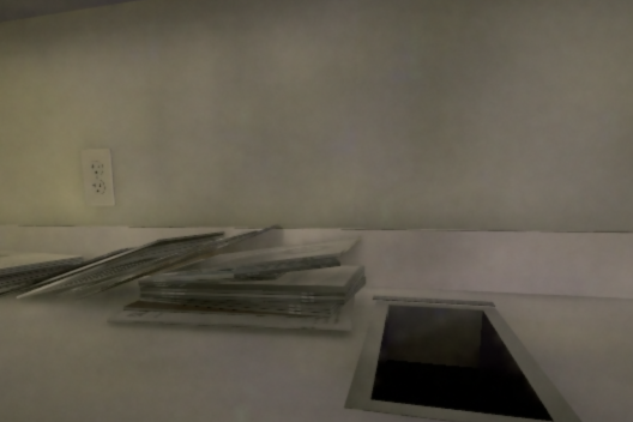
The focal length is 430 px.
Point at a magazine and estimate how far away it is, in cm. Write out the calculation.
Pixel: (284, 253)
Edges: (173, 268), (353, 246)
Apparent size = sqrt((353 - 173)^2 + (268 - 246)^2) = 181 px
Physical size: about 28.4 cm
Distance = focal length * physical size / apparent size = 430 * 28.4 / 181 = 67.5 cm
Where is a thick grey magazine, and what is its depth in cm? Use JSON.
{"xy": [233, 305], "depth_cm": 56.9}
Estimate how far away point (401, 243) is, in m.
0.74
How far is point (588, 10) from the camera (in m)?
0.63
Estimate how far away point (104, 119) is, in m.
0.88
